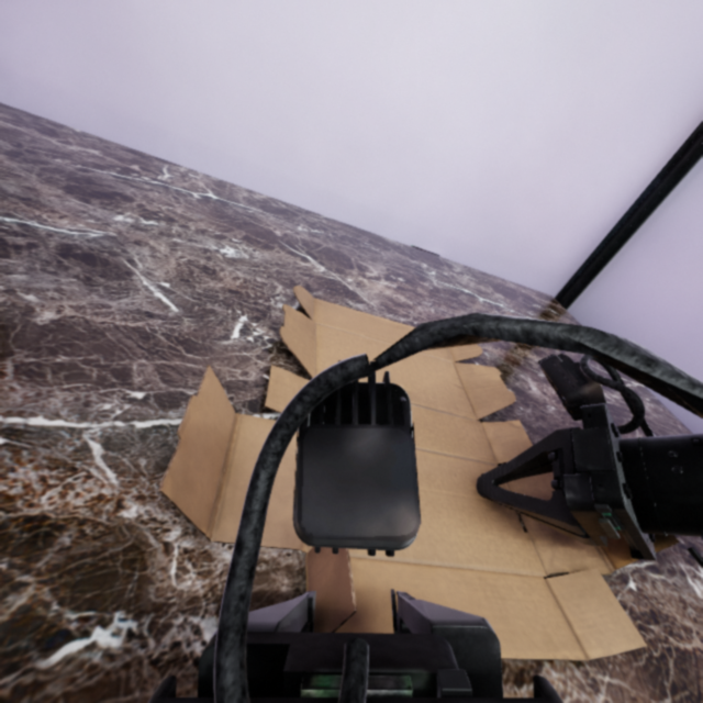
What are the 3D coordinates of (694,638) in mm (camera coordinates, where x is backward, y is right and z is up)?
(-272, 253, -212)

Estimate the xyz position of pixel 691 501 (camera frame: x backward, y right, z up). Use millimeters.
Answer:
(-199, 183, -81)

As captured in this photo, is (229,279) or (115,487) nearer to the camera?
(115,487)

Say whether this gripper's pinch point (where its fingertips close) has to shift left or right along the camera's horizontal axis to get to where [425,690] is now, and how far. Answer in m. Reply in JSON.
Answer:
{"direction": "right", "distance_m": 0.018}

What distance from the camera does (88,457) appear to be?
0.208 meters

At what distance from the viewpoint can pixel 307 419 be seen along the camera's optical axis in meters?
0.108

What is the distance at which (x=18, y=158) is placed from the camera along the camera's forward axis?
41.9 cm

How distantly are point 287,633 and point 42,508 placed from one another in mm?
153

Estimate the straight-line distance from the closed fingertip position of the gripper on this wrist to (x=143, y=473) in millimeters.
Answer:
136

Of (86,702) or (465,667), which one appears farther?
(86,702)

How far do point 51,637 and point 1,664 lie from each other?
15 mm

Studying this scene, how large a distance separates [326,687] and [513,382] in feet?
1.422

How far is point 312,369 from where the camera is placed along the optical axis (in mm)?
327

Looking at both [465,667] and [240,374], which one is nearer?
[465,667]

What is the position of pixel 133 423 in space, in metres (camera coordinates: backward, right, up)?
(-0.233, -0.138, -0.045)

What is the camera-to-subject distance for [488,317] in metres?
0.080

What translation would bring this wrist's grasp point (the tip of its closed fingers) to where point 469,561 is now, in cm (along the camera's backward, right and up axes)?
(-6.9, 7.8, -1.8)

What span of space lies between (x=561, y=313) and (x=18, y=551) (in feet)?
2.863

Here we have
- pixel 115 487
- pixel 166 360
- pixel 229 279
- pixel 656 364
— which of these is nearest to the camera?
pixel 656 364

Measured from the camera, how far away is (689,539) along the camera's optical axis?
14.16 inches

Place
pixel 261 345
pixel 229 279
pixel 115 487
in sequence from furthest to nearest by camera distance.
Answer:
pixel 229 279 → pixel 261 345 → pixel 115 487

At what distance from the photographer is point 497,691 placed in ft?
0.355

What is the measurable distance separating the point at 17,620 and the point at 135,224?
0.373 m

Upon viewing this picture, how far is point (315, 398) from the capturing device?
0.093m

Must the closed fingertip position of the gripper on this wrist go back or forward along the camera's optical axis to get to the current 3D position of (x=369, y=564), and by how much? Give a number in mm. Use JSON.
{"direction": "forward", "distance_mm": 42}

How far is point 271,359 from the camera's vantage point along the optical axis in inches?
12.87

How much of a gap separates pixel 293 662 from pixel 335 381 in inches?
2.94
